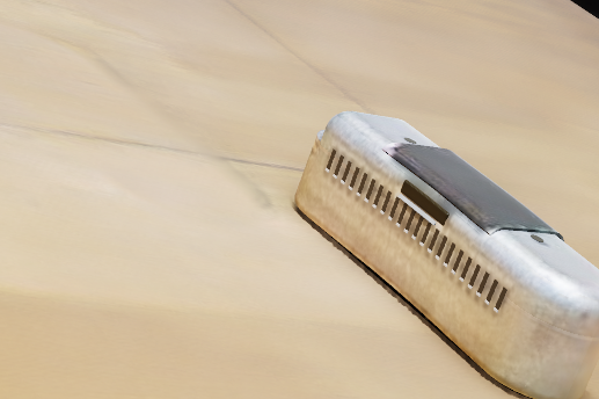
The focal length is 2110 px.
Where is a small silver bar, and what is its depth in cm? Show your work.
Position in the image: (413, 232)
Edges: (412, 307), (510, 194)
Size in pixels = √((510 - 412)² + (307 - 194)²) = 150 px
Actual size ≈ 3.1 cm
Depth = focal length × actual size / size in pixels = 2110 × 3.1 / 150 = 43.6 cm
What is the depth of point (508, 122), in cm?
59.8
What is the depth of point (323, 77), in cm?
56.6
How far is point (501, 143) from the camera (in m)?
0.573
